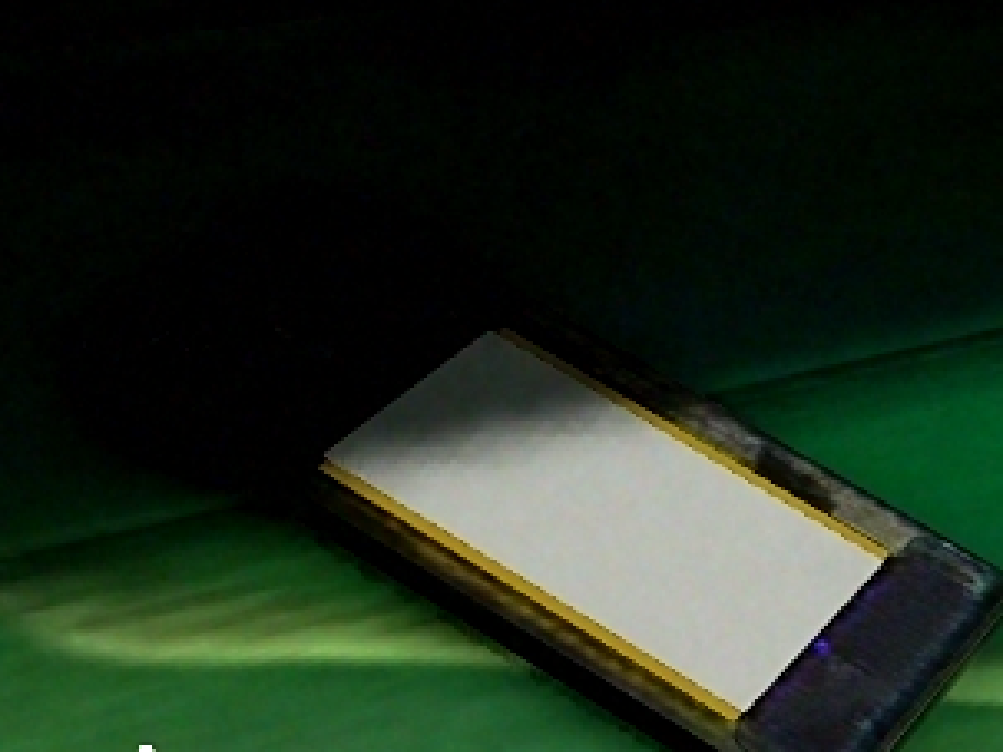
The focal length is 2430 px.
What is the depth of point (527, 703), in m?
0.41
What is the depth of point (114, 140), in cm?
49.1
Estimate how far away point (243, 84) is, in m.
0.52
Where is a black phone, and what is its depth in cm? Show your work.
Position in the image: (763, 660)
Edges: (201, 268), (926, 715)
Span in pixels = √((926 − 201)² + (715 − 268)²) = 852 px
Actual span ≈ 16.0 cm
Depth = focal length × actual span ÷ span in pixels = 2430 × 16.0 ÷ 852 = 45.6 cm
